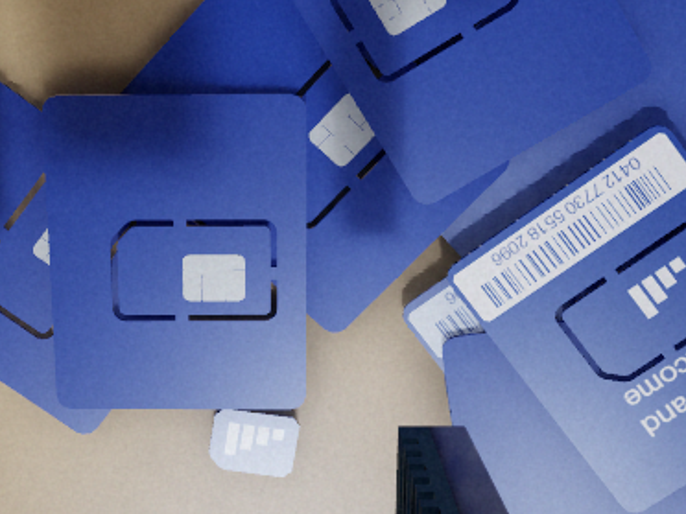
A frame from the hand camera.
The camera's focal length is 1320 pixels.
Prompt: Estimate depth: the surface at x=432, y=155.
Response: 8.6 in

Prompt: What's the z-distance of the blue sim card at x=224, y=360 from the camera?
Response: 9.0 in

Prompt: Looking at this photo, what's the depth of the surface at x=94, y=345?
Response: 8.9 in

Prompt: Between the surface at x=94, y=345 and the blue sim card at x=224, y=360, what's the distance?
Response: 0.9 in

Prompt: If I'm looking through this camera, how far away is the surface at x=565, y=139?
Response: 8.7 in

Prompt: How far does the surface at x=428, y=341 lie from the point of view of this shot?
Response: 9.1 in

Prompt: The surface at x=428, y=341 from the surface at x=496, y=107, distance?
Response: 1.7 in

